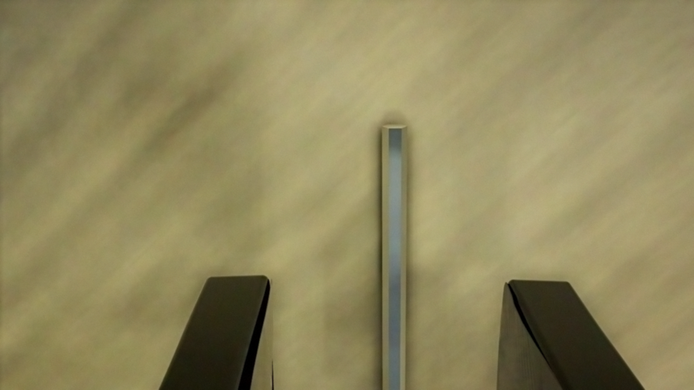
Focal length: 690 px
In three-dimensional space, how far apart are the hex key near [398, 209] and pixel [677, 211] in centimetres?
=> My estimate is 4.0cm.
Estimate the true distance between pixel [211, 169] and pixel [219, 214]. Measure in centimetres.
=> About 0.7cm.
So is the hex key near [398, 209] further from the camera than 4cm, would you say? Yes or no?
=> yes
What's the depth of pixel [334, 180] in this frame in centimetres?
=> Around 9.6cm.
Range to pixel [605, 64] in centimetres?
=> About 9.1cm.
